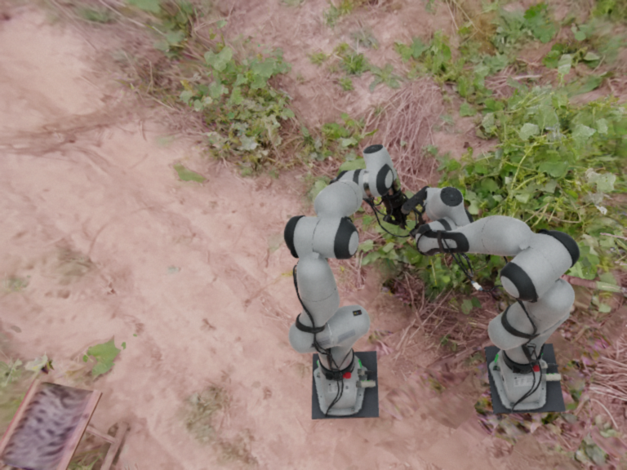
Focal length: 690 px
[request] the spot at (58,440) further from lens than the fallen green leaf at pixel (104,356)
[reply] no
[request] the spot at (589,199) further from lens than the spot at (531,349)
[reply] yes
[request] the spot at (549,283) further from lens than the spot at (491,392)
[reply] no
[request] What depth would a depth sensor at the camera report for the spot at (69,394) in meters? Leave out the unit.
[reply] 2.33
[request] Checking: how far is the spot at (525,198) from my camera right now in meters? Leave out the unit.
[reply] 2.58
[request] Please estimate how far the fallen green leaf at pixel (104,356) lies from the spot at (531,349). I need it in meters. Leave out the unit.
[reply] 1.60
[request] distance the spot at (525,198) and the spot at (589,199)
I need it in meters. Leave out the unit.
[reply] 0.23
